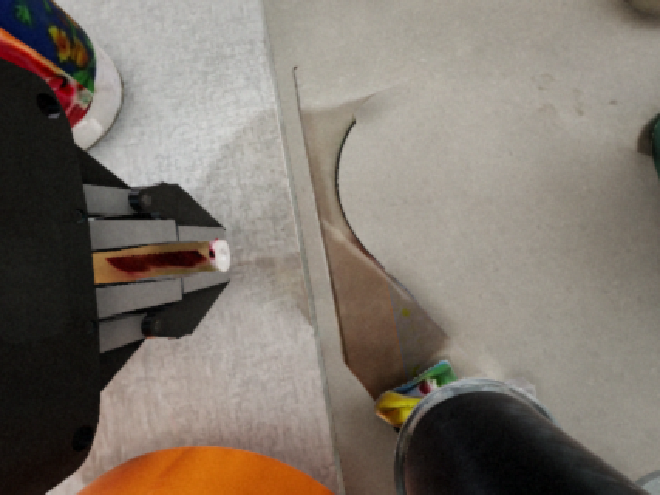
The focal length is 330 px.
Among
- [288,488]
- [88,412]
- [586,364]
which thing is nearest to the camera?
[88,412]

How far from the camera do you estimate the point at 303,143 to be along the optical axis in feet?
0.687

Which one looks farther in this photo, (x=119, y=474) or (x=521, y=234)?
(x=521, y=234)

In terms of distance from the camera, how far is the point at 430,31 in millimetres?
215

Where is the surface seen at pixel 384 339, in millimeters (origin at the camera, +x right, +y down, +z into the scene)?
(33, 54, 191)

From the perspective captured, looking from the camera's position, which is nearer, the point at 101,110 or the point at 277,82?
the point at 101,110

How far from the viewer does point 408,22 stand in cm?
21.7

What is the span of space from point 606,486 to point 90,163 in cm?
16.2

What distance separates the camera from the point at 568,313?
18.7cm

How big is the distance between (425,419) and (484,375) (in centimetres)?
6.7

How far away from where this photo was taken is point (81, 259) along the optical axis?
0.238 ft

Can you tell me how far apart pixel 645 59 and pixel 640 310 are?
0.533 feet

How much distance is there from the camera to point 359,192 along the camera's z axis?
203 mm

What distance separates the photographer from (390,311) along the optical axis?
193 millimetres

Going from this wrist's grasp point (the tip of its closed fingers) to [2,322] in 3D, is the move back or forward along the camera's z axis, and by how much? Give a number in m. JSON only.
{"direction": "back", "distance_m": 0.107}

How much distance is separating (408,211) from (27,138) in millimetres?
173

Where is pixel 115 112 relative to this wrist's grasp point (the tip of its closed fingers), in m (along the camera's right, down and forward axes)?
(-0.060, -0.083, 0.031)

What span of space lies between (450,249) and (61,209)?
18.1 centimetres

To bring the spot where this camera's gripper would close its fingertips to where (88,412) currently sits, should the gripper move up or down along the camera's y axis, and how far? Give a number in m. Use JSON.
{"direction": "down", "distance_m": 0.030}

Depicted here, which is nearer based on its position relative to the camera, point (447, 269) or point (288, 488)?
point (288, 488)

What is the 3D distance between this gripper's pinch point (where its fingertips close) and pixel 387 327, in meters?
0.110

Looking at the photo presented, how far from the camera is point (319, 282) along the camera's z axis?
197 millimetres

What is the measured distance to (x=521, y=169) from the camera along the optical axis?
0.199m

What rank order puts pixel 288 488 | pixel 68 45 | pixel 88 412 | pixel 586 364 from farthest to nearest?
1. pixel 586 364
2. pixel 68 45
3. pixel 288 488
4. pixel 88 412

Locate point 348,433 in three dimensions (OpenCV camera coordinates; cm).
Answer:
(1.1, 10.6, 18.5)

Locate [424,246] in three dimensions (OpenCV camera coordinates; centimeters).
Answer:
(5.8, 0.0, 19.7)

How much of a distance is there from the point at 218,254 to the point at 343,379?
0.331 feet
